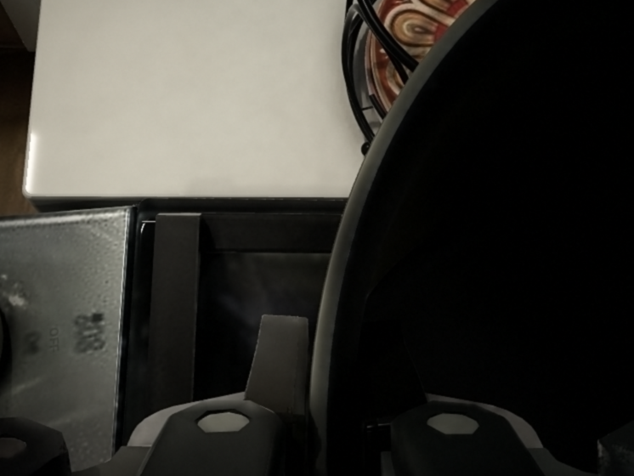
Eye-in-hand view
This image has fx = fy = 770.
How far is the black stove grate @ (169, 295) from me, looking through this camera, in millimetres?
Approximately 246 millimetres.

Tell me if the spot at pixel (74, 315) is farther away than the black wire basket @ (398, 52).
Yes.

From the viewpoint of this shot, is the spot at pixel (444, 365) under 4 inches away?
No.

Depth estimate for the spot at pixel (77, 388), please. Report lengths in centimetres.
Approximately 25.5 centimetres.

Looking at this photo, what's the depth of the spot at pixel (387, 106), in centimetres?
Approximately 27.0 centimetres.

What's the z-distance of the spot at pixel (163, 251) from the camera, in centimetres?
Approximately 25.1 centimetres.

